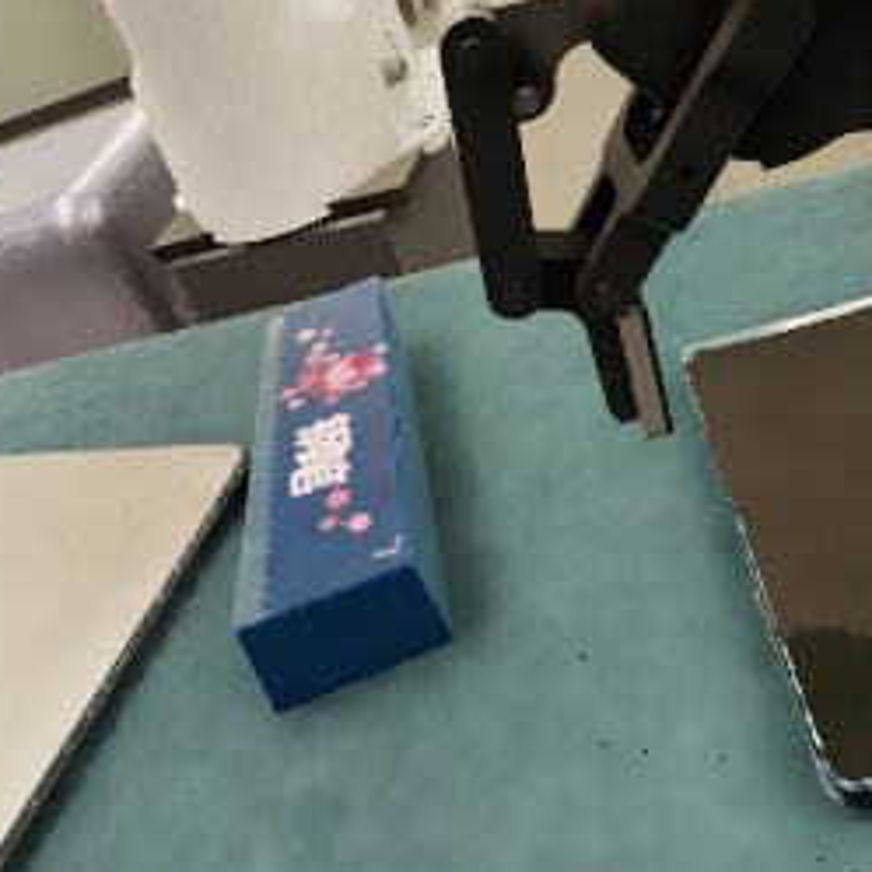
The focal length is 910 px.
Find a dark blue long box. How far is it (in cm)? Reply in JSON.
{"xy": [320, 453], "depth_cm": 28.6}
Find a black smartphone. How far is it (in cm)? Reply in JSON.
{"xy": [817, 425], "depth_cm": 25.9}
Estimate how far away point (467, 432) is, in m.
0.33
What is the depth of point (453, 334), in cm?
37.9
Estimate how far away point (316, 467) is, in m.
0.28
